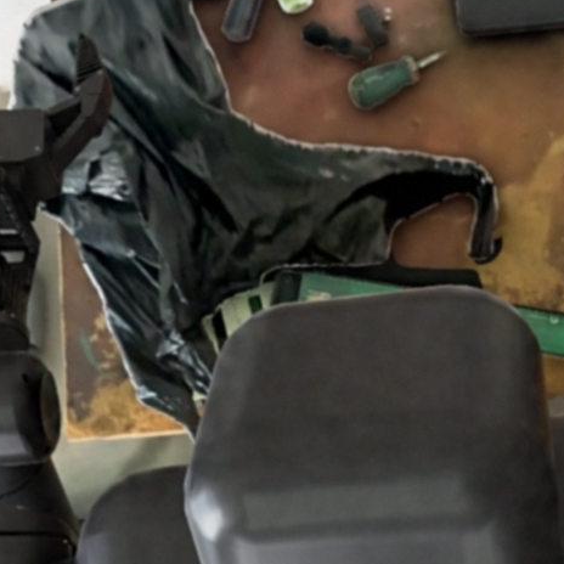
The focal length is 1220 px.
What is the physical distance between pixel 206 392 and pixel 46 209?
8.52 inches

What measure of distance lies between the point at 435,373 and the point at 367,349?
36 millimetres

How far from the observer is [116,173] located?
3.470 feet

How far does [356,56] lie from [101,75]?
1.020 ft

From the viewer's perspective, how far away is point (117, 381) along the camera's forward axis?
1102 mm

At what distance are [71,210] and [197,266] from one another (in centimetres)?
12.3

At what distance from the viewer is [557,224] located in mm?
1087

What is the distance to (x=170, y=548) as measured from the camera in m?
0.610

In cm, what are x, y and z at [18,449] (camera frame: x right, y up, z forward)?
(-17.1, -10.9, 78.2)

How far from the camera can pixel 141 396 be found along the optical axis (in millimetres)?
1035

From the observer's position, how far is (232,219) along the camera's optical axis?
1041mm

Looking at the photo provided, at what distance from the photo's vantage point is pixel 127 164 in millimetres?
1059

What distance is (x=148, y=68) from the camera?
1090mm

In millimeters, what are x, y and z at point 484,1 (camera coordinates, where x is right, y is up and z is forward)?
(180, 250, 1129)

